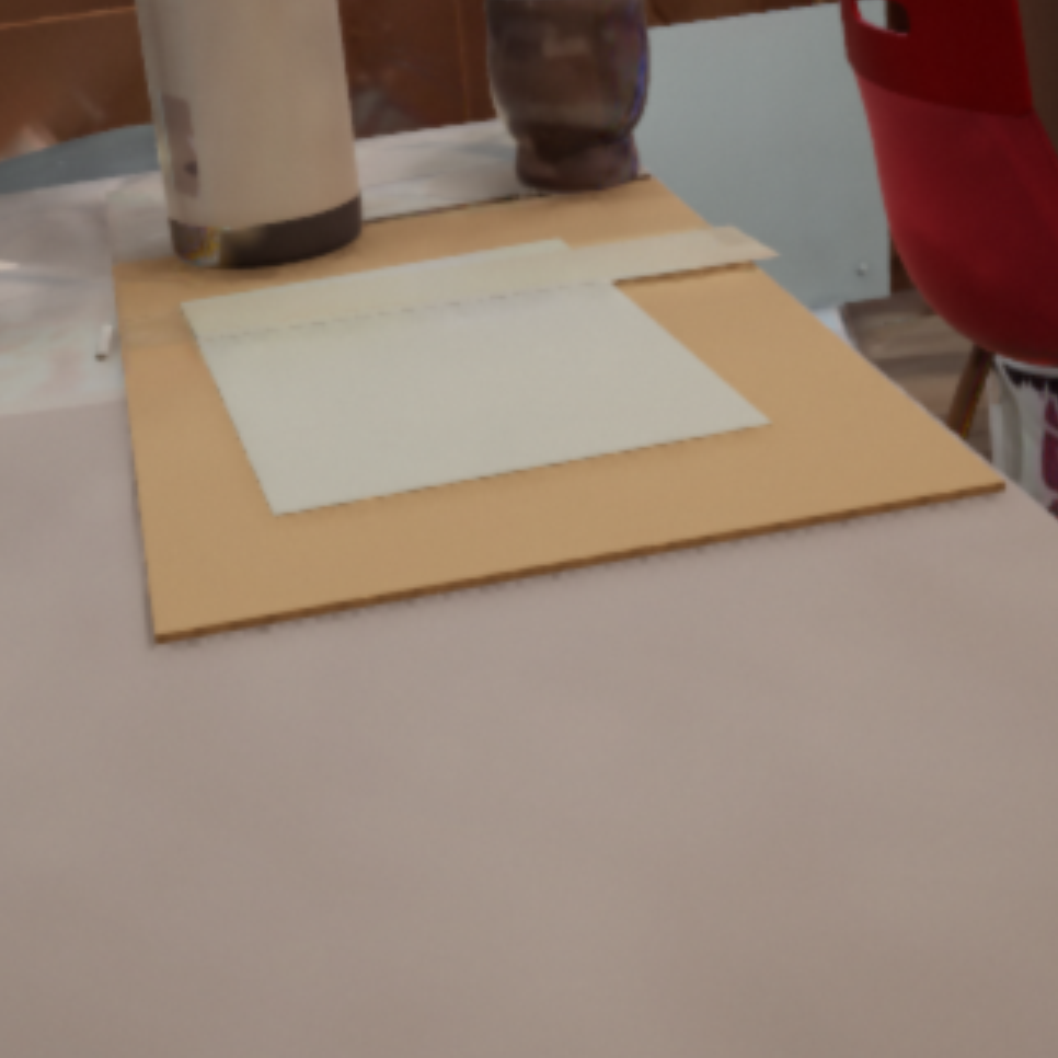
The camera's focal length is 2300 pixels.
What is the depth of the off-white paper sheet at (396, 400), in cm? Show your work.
Real size ≈ 16.0 cm
Edges: (234, 430), (684, 348)
Size in the image = √((684 - 234)² + (430 - 348)²) = 457 px
Depth = focal length · real size / size in the image = 2300 · 16.0 / 457 = 80.5 cm
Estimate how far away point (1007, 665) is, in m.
0.558
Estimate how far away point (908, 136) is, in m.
2.157
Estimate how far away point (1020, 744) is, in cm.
52.1
